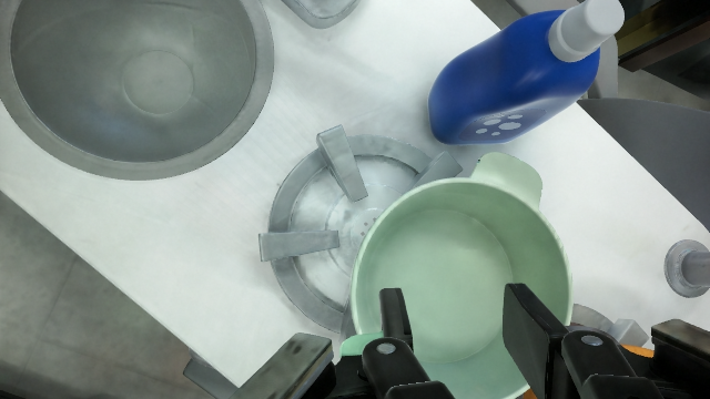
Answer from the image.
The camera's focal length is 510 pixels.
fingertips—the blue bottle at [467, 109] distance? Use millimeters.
The separation between the fingertips and the blue bottle at [467, 109] measures 162 mm.

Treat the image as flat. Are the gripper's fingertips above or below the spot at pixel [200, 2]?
In the image, the gripper's fingertips are below the spot at pixel [200, 2].

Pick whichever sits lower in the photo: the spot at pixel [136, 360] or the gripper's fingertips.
The spot at pixel [136, 360] is lower in the photo.

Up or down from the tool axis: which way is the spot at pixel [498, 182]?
For pointing at the spot at pixel [498, 182], the required vertical shift in the tool frame is up.

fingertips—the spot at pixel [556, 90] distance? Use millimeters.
The separation between the fingertips and the spot at pixel [556, 90] measures 159 mm.

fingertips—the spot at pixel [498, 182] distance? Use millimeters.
The separation between the fingertips and the spot at pixel [498, 182] measures 119 mm.

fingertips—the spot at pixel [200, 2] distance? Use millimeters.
The separation between the fingertips and the spot at pixel [200, 2] measures 298 mm.

